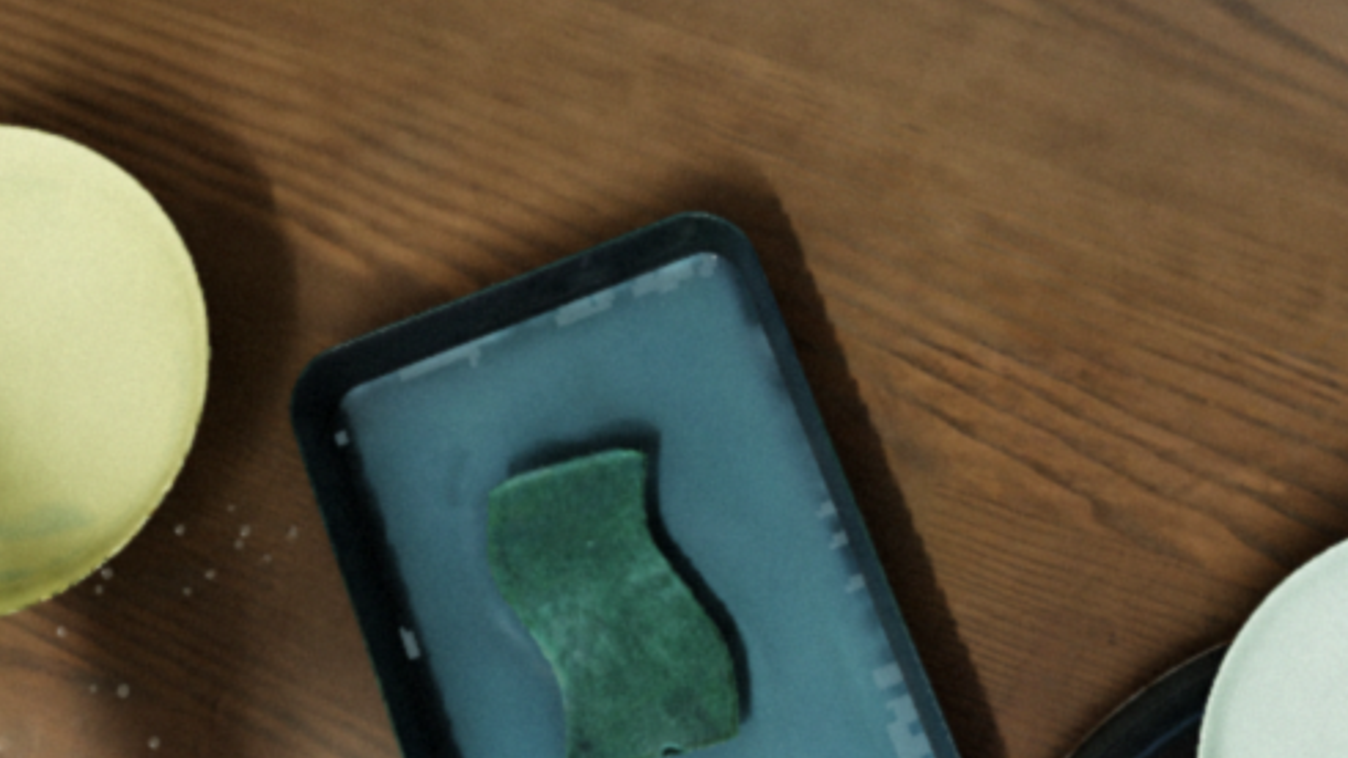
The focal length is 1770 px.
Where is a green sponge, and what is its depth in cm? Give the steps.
Position in the image: (597, 611)
Opposite edges: (554, 462), (663, 757)
Apparent size = sqrt((663 - 554)**2 + (757 - 462)**2) = 314 px
Physical size ~ 11.4 cm
Distance from the camera = focal length * physical size / apparent size = 1770 * 11.4 / 314 = 64.3 cm
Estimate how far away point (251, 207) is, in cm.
72.4
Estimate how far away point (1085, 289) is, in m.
0.70
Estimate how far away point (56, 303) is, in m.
0.67
